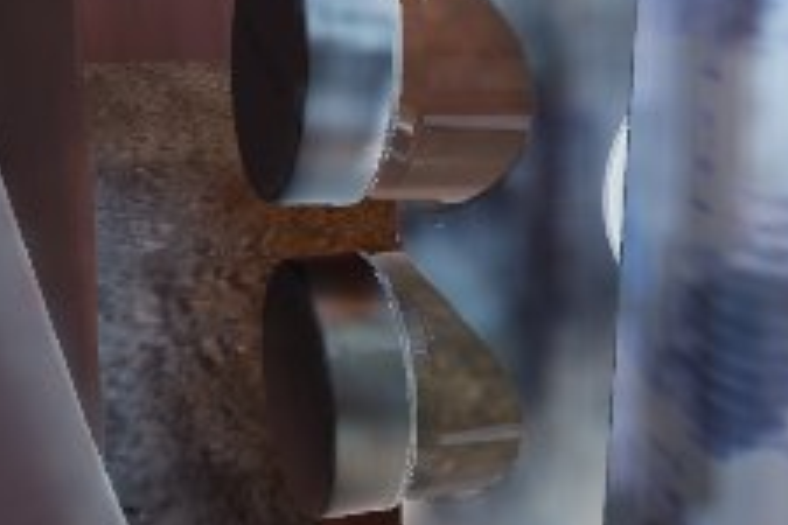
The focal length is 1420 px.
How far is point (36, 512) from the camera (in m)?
0.112
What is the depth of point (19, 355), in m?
0.119
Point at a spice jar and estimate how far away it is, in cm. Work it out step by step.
Pixel: (379, 386)
Edge pixels: (359, 252), (412, 499)
Size in the image = √((412 − 359)² + (499 − 252)²) = 253 px
Real size ≈ 4.3 cm
Depth = focal length × real size / size in the image = 1420 × 4.3 / 253 = 24.1 cm
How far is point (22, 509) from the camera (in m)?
0.110
